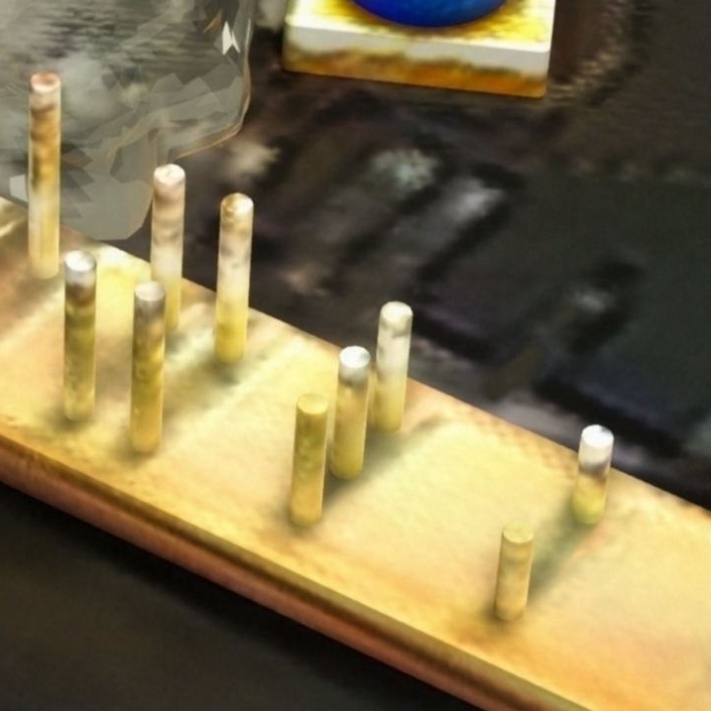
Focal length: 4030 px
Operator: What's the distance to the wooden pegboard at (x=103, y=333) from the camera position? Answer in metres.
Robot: Approximately 0.728 m
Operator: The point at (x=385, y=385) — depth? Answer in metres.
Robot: Approximately 0.705 m
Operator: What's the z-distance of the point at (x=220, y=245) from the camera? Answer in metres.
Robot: Approximately 0.708 m
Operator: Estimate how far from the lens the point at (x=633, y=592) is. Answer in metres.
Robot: Approximately 0.687 m
